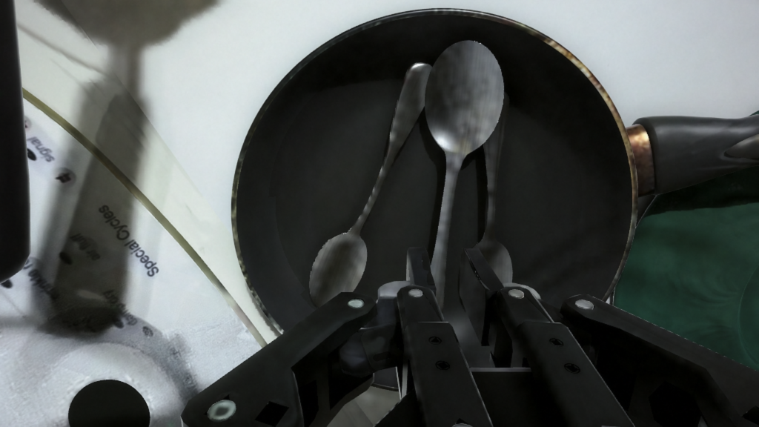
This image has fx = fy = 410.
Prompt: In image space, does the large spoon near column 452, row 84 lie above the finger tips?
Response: Yes.

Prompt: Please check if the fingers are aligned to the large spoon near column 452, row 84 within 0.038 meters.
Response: No.

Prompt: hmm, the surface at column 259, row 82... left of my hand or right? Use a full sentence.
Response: Aligning the TCP with the surface at column 259, row 82 requires a shift to the left.

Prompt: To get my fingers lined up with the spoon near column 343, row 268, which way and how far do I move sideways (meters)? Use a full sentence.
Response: Laterally, the spoon near column 343, row 268 lies away from the gripper tips by 0.046 meters to the left.

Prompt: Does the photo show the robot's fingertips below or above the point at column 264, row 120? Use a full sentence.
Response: In the photo, the robot's fingertips are below the point at column 264, row 120.

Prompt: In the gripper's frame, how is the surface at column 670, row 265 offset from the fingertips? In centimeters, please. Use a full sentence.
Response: Measured from the fingertips in the gripper's own frame, the surface at column 670, row 265 lies 14.3 centimeters to the right, 2.9 centimeters down and 5.9 centimeters forward.

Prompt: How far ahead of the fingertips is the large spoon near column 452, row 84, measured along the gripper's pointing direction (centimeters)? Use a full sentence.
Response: The axial distance from the jaws to the large spoon near column 452, row 84 is 6.1 centimeters.

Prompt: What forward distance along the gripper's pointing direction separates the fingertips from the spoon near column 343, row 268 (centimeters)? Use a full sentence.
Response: Counting only the direction the gripper points, the spoon near column 343, row 268 is ahead of the jaw tips by 7.1 centimeters.

